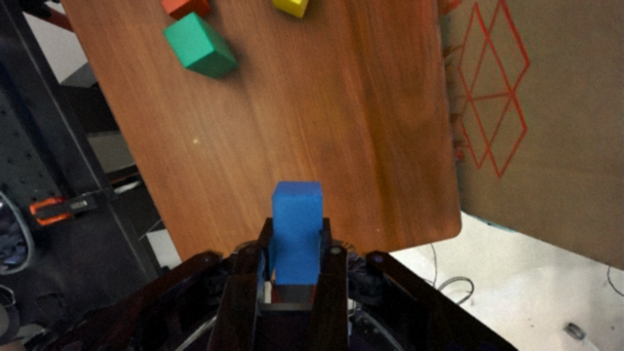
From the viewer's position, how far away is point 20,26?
0.26m

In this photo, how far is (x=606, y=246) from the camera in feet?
0.55

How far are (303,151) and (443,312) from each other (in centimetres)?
19.7

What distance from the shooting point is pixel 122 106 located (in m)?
0.24

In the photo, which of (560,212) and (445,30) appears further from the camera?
(445,30)

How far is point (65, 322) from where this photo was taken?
34.5 cm

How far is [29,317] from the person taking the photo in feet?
1.15

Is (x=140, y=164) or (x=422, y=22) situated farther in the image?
(x=140, y=164)

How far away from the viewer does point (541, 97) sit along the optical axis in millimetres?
179

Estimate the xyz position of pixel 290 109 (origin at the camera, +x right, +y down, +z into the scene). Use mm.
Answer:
(-23, -68, 243)

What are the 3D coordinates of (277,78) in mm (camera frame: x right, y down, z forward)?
(-35, -97, 235)

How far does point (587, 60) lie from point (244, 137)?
270 mm

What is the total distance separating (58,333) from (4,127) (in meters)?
0.28

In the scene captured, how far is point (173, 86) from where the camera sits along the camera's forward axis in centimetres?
23.7

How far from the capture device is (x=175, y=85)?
0.778 ft

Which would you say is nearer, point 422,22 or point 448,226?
point 422,22

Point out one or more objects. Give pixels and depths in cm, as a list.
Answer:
- green rectangular block (202, 55): 17.5 cm
- coiled grey cable (17, 214): 28.8 cm

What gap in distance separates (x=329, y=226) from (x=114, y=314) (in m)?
0.10
